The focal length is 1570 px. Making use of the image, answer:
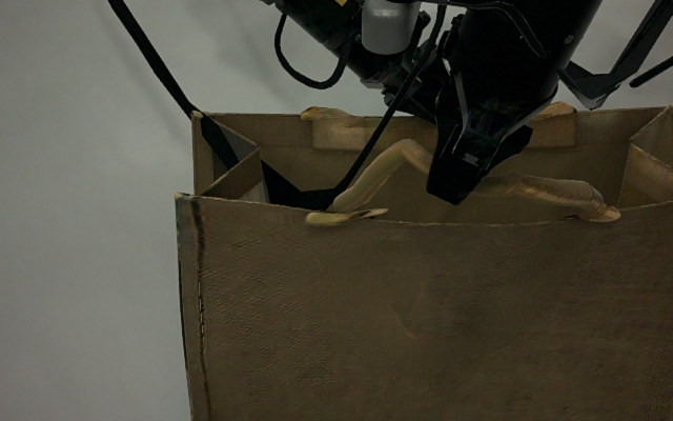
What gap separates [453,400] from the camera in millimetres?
1199

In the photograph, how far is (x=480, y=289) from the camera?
3.643 ft

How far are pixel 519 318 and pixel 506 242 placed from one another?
0.095m

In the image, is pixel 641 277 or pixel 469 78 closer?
pixel 469 78

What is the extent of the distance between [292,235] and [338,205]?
5.4cm

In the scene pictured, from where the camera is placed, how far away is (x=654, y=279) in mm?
1113

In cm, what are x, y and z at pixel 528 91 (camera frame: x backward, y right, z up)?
(-83.9, 10.3, 6.4)

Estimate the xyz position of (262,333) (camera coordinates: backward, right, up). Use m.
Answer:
(-1.145, -0.054, -0.090)

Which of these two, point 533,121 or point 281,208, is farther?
point 533,121

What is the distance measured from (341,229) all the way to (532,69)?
26.9 cm

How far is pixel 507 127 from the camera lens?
0.818 meters

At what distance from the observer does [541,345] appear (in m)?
1.162

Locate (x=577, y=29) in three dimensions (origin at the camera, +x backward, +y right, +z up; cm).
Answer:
(-81.8, 12.6, 9.4)

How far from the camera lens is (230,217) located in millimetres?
1074

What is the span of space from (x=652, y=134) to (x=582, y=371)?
18.5 cm

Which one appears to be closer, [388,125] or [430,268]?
[430,268]

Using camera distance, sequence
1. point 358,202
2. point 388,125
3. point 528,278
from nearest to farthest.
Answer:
point 358,202 < point 528,278 < point 388,125

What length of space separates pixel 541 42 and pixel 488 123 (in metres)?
0.051

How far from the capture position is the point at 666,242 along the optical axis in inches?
42.91

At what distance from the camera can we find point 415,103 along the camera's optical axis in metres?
1.158

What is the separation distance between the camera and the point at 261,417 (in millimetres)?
1201

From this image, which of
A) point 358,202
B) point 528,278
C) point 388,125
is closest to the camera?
point 358,202

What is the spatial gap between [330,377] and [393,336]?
0.064 meters
